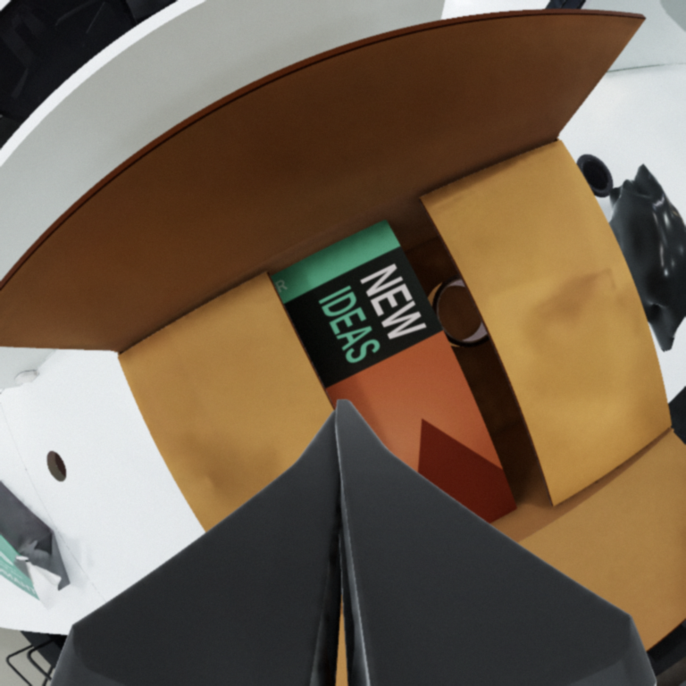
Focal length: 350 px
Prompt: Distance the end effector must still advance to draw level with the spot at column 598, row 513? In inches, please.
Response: About 2.1 inches.

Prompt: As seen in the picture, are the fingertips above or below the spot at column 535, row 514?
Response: The fingertips appear above the spot at column 535, row 514 in the picture.

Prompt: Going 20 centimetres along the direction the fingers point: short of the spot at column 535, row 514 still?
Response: No

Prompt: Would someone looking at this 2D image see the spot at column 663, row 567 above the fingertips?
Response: No.

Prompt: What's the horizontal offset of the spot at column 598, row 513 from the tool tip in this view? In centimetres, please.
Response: Should be 20.0 centimetres to the right.

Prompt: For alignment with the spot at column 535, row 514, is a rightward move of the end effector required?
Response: Yes

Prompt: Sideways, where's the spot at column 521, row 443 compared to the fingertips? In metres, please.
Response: Probably 0.212 metres to the right.

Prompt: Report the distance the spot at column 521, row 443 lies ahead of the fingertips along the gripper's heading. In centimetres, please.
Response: It's 20.9 centimetres.

